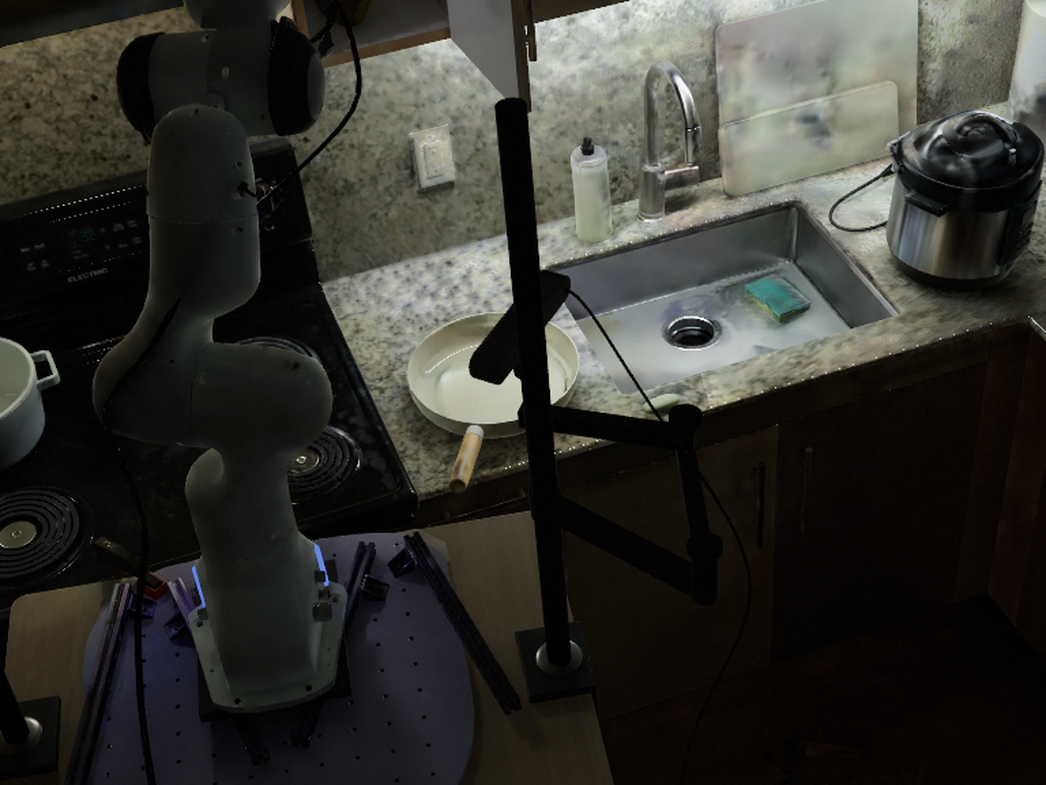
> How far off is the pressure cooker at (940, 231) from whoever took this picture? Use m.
2.82 meters.
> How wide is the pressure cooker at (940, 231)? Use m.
0.24 meters.
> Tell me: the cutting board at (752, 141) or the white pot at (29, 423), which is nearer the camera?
The white pot.
